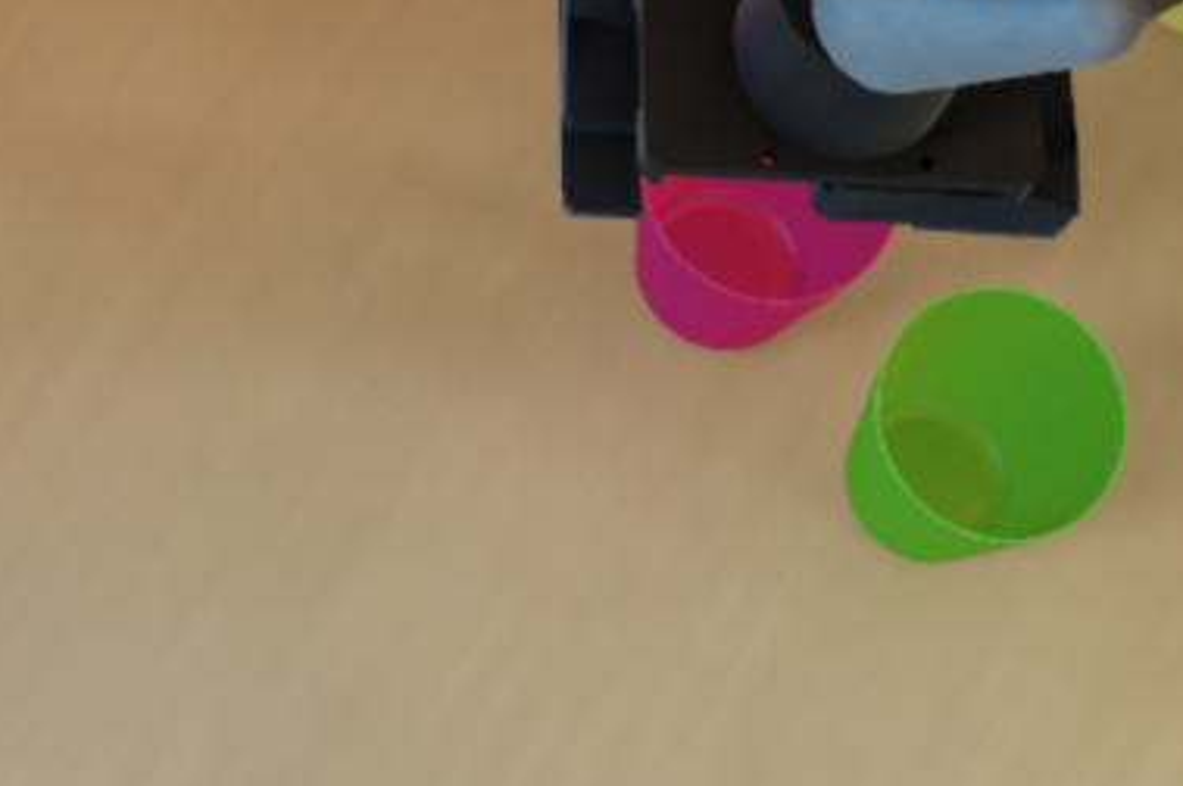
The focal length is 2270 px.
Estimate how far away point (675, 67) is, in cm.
55.8
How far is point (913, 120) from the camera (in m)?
0.546
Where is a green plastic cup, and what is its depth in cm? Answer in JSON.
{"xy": [1006, 388], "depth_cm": 72.3}
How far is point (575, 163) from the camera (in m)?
0.578
